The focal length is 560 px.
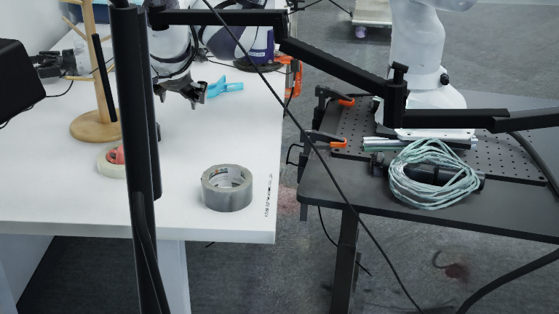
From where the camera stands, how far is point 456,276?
6.536ft

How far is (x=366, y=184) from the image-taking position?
1.16 m

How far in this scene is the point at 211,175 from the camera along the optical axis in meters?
1.12

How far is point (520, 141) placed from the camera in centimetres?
123.8

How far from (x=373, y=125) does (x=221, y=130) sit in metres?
0.37

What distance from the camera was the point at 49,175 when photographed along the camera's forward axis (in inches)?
46.51

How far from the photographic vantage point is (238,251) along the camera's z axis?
2.08 meters

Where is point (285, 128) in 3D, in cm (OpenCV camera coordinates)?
(3.2, -15.0, 290.1)

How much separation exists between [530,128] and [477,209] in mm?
391

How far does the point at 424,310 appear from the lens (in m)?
1.85

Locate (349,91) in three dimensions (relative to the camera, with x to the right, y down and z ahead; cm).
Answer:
(19.2, -18.0, 152.5)

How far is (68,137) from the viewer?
4.324 feet

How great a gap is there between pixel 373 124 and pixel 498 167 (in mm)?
304

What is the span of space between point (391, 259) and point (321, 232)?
28.9 cm

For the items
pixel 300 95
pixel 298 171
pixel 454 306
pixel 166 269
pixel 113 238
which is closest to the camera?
pixel 166 269

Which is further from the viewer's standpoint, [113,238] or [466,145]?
[113,238]

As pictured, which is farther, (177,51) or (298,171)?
(298,171)

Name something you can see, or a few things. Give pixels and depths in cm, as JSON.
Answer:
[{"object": "blue plastic clamp", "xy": [218, 89], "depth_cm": 152.2}]
